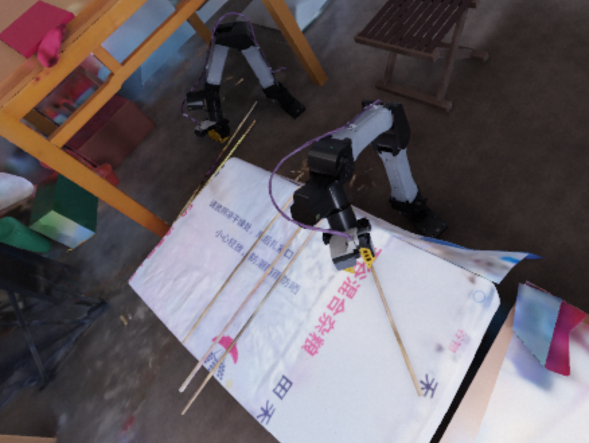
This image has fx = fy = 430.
**Question:** Roughly how far is the printed sheet at (x=457, y=255) from the folding stool at (x=408, y=47) in the actual scene?
**Answer:** about 71.8 centimeters

**Question:** Roughly how far is pixel (x=12, y=27) from pixel (x=338, y=261) in the actual scene?
**Answer:** about 112.5 centimeters

**Question:** Roughly how far is pixel (x=420, y=229) from pixel (x=94, y=121) in the actual scene?
**Answer:** about 158.3 centimeters

**Question:** Roughly how far is pixel (x=82, y=135) from pixel (x=54, y=32) in the actual scene?
**Answer:** about 101.9 centimeters

**Question:** Work out how far the folding stool at (x=408, y=47) is from the camera's viewpoint.
**Answer:** about 125.8 centimeters

**Question:** depth of the printed sheet at (x=457, y=255)
**Answer:** about 89.2 centimeters

**Question:** Need to know if pixel (x=338, y=261) is further from the camera than pixel (x=420, y=229).
**Answer:** nope

**Question:** In this picture, how far from the camera is pixel (x=94, y=121)?
**Answer:** about 202.1 centimeters

